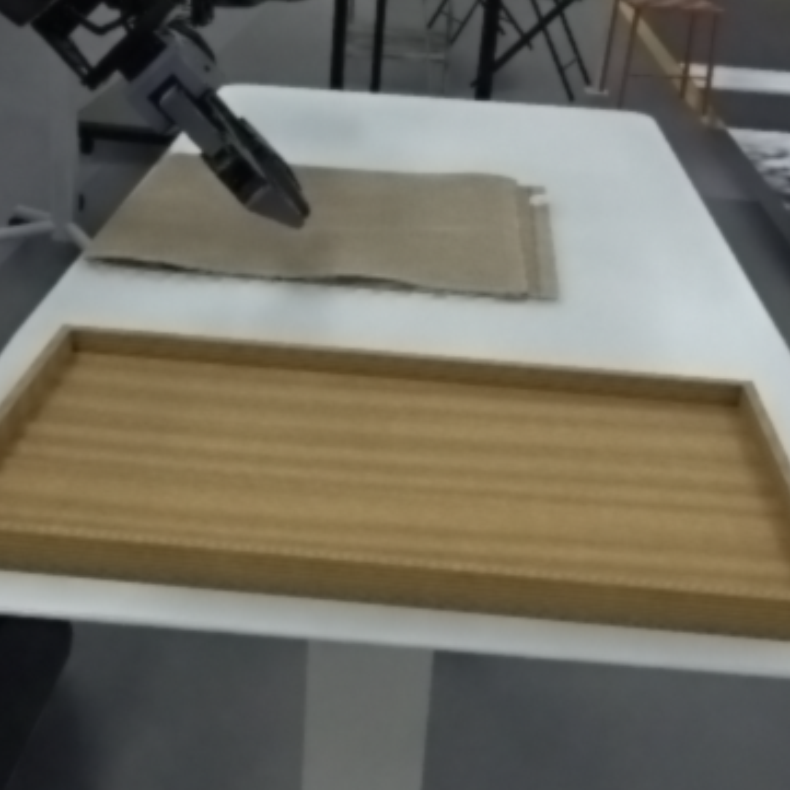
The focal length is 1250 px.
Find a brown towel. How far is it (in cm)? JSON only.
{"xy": [451, 241], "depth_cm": 113.2}
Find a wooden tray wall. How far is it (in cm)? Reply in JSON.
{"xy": [749, 611], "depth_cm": 62.4}
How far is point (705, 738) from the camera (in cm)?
173.3
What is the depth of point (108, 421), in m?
0.784
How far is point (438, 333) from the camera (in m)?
0.962
